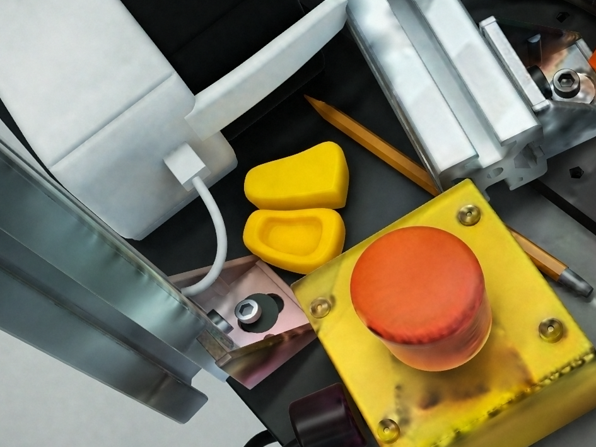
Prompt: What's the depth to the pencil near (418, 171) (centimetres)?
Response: 37.8 cm

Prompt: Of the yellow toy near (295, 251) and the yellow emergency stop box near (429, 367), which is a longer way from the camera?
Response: the yellow toy

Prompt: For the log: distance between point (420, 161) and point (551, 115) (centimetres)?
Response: 7.0 cm

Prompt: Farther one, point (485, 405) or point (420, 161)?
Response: point (420, 161)

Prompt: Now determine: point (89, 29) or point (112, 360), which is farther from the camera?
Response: point (89, 29)

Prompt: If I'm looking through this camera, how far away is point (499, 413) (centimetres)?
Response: 28.7 cm

